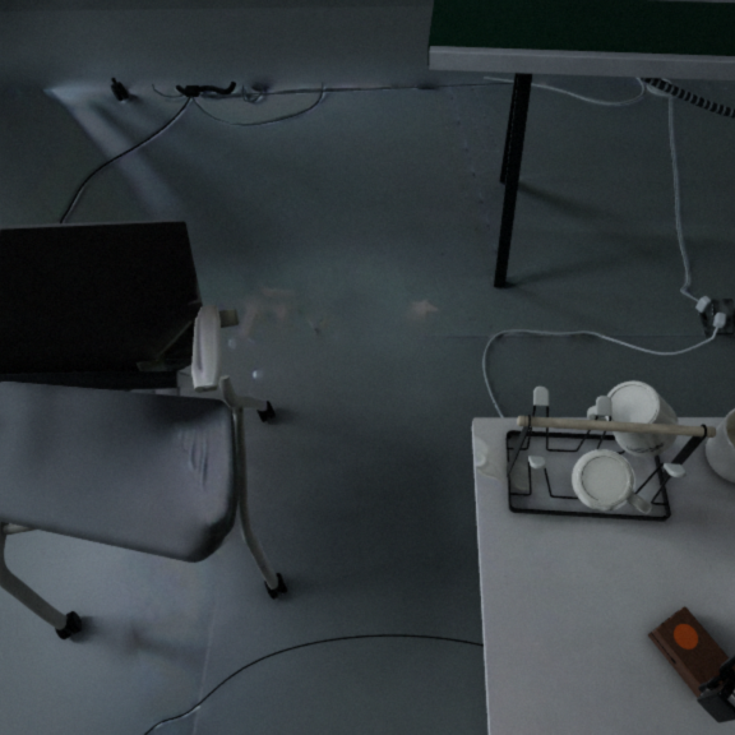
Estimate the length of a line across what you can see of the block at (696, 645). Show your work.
Real size ≈ 5.8 cm
Opposite edges: (672, 666), (710, 635)
Size in pixels = sqrt((710 - 672)^2 + (666 - 635)^2) = 49 px
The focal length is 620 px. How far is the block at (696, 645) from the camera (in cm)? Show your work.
Depth = focal length * real size / size in pixels = 620 * 5.8 / 49 = 73.4 cm
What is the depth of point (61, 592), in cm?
154.3
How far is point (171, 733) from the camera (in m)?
1.374
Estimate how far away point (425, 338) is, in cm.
195.1
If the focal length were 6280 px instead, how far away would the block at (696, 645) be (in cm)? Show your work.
Depth = focal length * real size / size in pixels = 6280 * 5.8 / 49 = 743.3 cm
